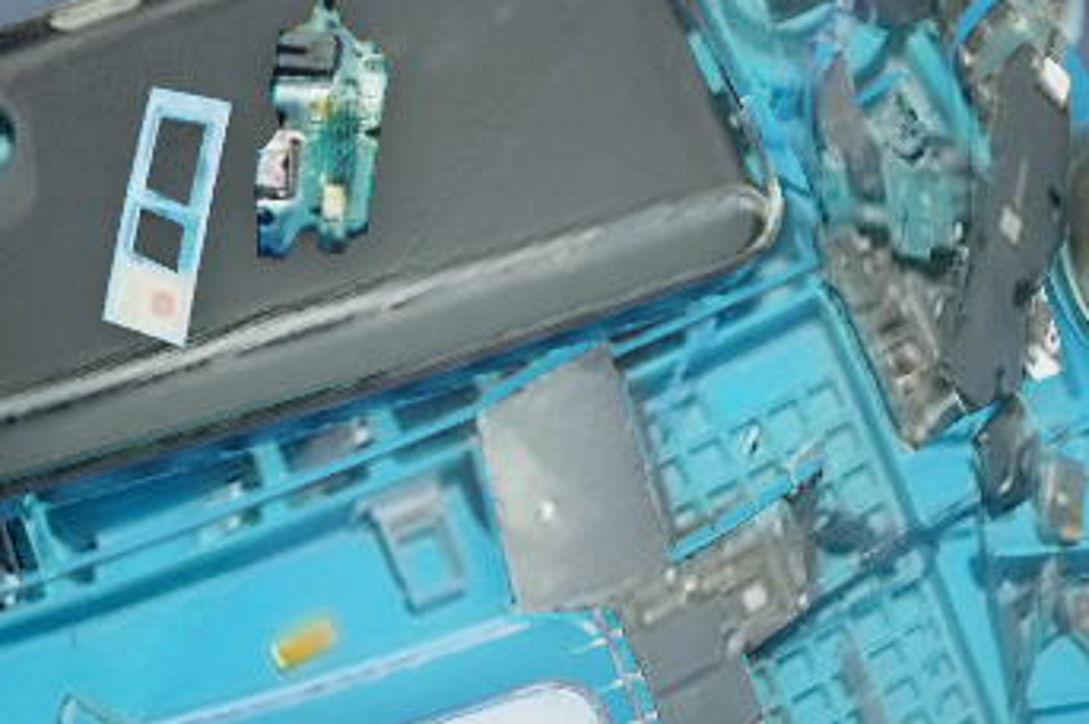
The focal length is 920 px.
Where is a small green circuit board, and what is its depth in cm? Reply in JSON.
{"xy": [312, 144], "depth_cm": 15.0}
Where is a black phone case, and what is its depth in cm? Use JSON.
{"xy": [550, 134], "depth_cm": 15.2}
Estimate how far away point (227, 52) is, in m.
0.158
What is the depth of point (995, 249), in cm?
14.7
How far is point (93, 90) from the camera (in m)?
0.156
